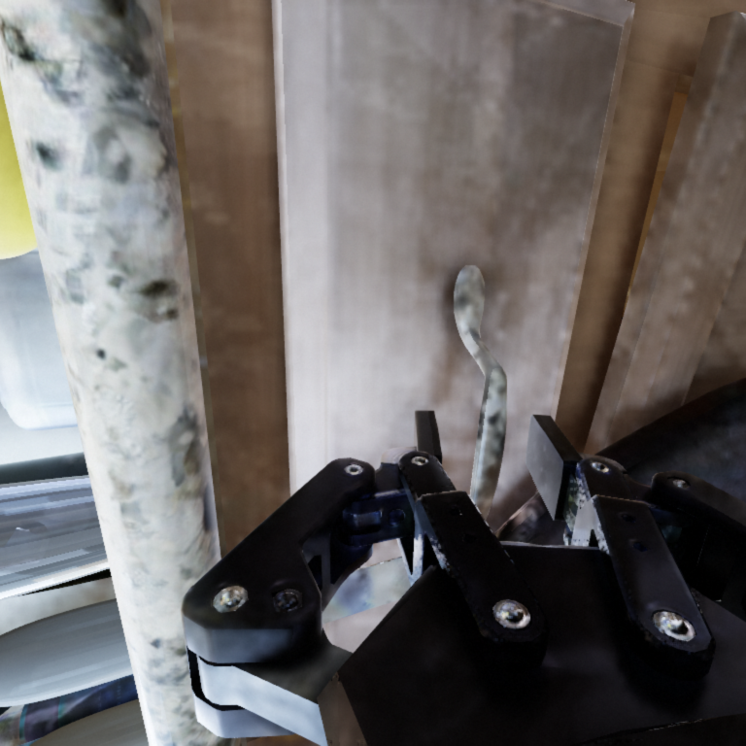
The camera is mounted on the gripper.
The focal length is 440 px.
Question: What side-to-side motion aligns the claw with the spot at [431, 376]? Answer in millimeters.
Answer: 19 millimeters left.

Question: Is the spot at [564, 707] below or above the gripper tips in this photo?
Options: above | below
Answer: below

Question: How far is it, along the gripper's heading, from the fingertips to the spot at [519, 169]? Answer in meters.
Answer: 0.022 meters.

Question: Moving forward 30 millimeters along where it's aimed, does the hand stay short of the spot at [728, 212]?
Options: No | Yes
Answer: Yes

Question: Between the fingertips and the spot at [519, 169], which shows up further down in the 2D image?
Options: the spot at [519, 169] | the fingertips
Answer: the fingertips

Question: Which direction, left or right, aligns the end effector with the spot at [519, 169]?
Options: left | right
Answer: right

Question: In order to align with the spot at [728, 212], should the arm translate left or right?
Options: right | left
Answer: right

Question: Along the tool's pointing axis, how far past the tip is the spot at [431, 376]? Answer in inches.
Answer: 0.5 inches.

